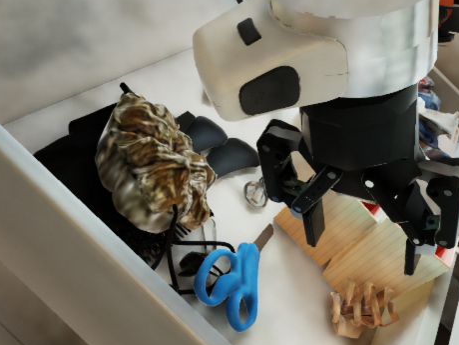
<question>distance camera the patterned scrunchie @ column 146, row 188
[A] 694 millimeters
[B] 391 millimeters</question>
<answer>B</answer>
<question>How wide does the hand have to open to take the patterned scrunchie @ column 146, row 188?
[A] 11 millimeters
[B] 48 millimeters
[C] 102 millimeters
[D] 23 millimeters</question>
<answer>C</answer>
